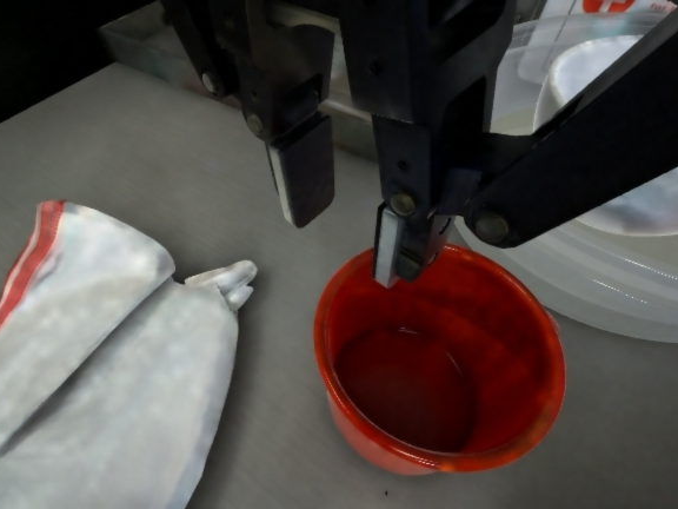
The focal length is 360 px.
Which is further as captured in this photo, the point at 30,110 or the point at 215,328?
the point at 30,110

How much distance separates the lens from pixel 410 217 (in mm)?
81

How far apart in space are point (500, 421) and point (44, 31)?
59.9 centimetres

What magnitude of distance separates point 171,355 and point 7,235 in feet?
0.659

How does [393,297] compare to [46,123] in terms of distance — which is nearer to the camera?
[393,297]

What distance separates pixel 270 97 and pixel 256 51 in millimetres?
14

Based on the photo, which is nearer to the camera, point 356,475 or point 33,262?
point 356,475

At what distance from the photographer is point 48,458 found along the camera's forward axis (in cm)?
15.2

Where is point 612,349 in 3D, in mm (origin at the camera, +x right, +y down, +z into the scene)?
(157, 55, 226)

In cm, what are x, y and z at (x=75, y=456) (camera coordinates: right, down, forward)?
(-12.1, 9.3, 15.4)

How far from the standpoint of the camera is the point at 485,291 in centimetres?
16.7

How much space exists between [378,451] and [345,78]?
0.366 meters

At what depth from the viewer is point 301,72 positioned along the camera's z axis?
91 millimetres

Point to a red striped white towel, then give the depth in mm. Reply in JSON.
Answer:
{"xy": [118, 383], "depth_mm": 180}

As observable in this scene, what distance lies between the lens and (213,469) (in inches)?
7.03

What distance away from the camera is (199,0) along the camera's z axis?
8.7cm

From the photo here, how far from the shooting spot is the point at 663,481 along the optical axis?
188mm

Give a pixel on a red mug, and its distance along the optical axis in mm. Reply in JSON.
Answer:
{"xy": [492, 389], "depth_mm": 180}

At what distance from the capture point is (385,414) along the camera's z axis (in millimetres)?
197
